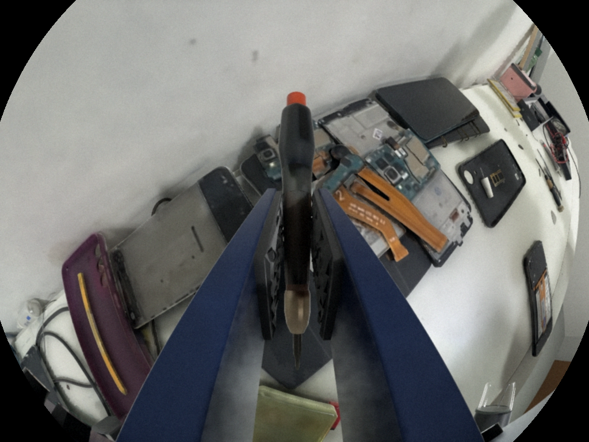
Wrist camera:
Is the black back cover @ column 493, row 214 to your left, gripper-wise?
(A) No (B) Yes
(A) No
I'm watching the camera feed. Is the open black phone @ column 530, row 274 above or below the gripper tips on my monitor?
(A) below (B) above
(A) below
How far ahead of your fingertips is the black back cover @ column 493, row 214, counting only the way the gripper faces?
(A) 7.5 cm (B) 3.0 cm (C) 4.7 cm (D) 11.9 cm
(A) 7.5 cm
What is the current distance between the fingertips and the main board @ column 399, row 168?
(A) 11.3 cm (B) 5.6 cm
(A) 11.3 cm
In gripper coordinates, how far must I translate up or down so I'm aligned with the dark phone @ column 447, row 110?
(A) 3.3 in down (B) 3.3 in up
(B) 3.3 in up
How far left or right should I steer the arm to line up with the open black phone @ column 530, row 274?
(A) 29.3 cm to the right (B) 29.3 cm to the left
(A) 29.3 cm to the right
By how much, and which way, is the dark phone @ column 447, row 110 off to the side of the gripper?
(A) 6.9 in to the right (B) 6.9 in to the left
(A) 6.9 in to the right
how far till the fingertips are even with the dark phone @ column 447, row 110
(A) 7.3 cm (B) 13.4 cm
(B) 13.4 cm
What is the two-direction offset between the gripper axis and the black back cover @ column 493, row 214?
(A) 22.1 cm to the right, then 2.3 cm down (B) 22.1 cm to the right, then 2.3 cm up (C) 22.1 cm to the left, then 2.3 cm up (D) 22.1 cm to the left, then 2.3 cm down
(A) 22.1 cm to the right, then 2.3 cm down
